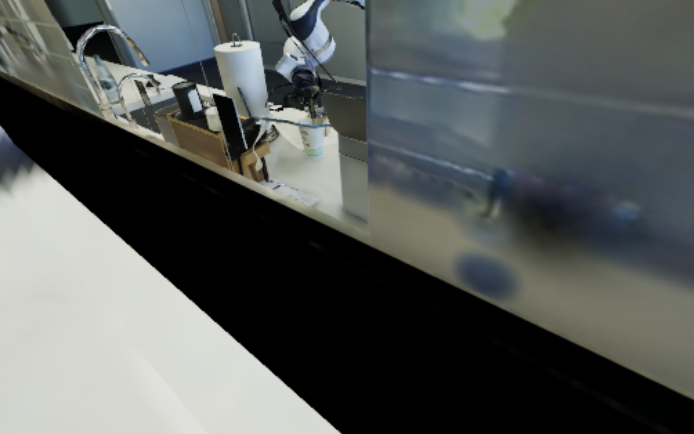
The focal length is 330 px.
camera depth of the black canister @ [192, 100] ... 893 mm
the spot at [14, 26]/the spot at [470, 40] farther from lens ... the spot at [14, 26]
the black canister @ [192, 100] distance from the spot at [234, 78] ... 201 mm
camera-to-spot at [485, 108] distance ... 365 mm
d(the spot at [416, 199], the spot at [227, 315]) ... 1165 mm
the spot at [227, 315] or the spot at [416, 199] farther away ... the spot at [227, 315]
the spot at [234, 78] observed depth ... 1039 mm
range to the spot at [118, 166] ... 1217 mm
